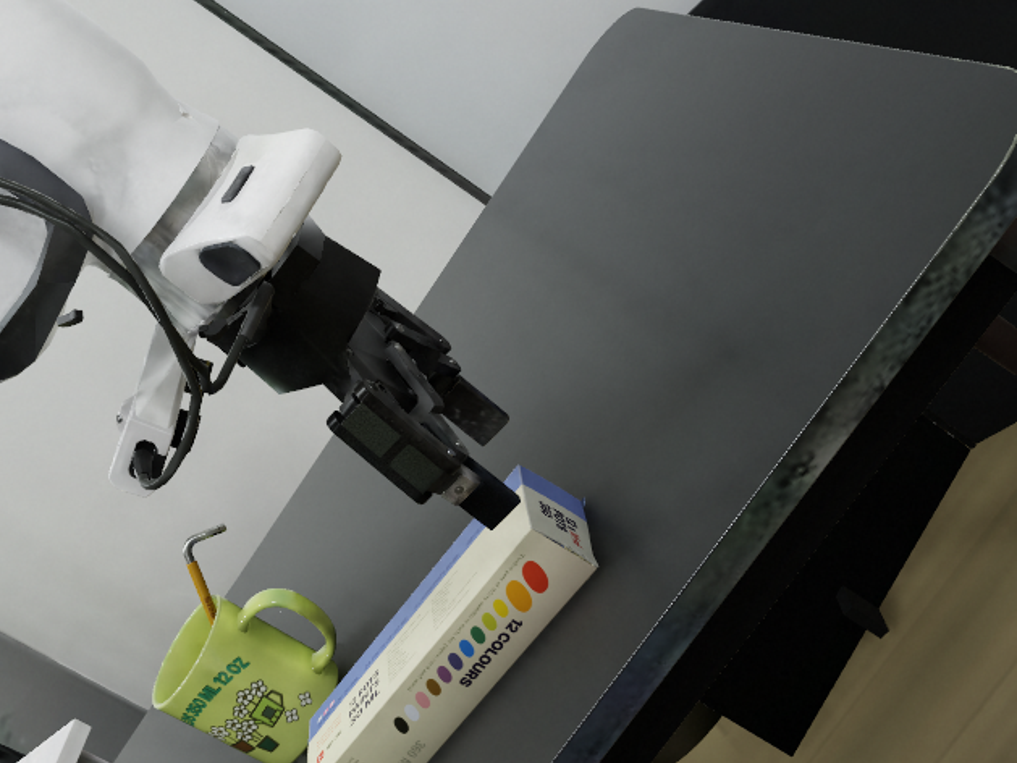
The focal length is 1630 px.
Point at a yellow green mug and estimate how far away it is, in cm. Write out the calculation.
Position in the image: (254, 697)
Edges: (218, 738), (292, 590)
Size in pixels = sqrt((292 - 218)**2 + (738 - 590)**2) = 165 px
Actual size ~ 11.2 cm
Depth = focal length * actual size / size in pixels = 1630 * 11.2 / 165 = 110.6 cm
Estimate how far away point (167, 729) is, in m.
1.405
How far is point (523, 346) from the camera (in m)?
1.104
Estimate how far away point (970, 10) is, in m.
1.482
